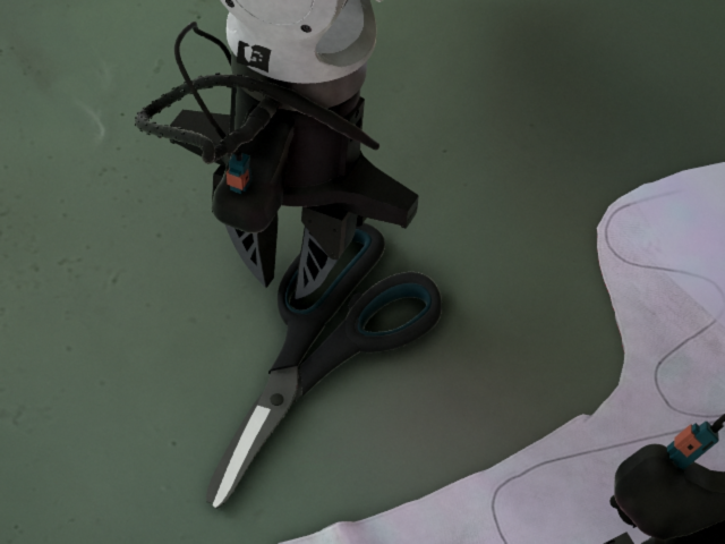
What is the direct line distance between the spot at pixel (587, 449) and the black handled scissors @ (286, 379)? 0.18 m
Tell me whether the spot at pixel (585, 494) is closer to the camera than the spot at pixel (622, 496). no
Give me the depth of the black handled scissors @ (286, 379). 1.69 m
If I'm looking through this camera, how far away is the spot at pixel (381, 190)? 1.64 m
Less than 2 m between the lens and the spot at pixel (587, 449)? yes
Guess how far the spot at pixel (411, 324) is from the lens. 1.71 m
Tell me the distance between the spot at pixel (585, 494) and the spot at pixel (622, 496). 0.32 m
